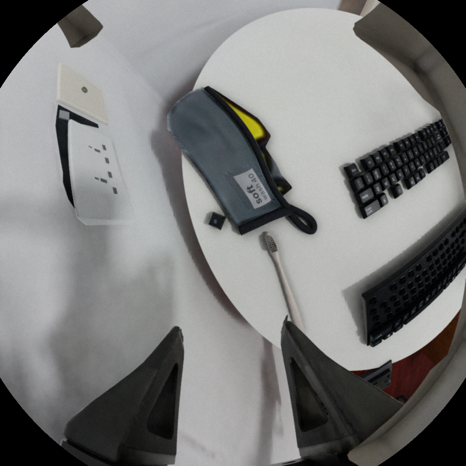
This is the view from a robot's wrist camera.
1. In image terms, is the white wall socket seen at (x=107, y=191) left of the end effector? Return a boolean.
true
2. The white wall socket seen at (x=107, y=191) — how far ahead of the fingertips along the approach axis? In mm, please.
89 mm
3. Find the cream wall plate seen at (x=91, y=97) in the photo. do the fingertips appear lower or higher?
lower
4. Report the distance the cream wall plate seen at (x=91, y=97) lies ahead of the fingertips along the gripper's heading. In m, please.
0.147 m
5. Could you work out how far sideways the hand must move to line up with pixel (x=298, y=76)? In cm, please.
right by 10.4 cm
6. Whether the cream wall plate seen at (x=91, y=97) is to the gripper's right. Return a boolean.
false
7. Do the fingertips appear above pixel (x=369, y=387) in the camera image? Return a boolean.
true
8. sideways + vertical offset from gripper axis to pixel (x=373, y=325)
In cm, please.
right by 21.8 cm and down by 12.8 cm
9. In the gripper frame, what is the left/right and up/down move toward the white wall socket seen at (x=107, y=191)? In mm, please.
left by 113 mm and up by 63 mm
